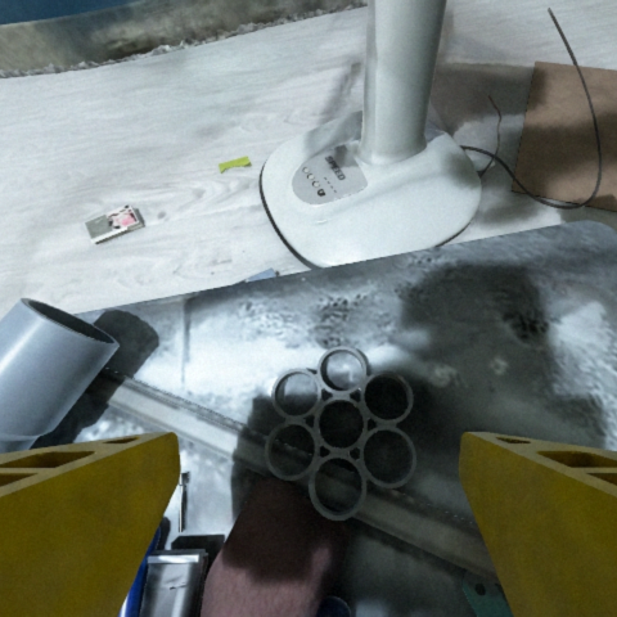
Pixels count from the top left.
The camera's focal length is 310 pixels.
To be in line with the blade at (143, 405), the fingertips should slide 8.2 cm left.
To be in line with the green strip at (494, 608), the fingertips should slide 5.8 cm right.
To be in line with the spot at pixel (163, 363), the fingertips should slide 7.8 cm left.
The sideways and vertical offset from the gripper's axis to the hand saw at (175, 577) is 5.0 cm left and 5.7 cm down.
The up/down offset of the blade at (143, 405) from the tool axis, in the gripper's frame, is 1.5 cm down.
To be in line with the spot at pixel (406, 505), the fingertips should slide 3.2 cm right.
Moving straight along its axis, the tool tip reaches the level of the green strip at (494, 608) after 0.8 cm.
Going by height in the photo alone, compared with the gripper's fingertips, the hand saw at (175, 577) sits lower.
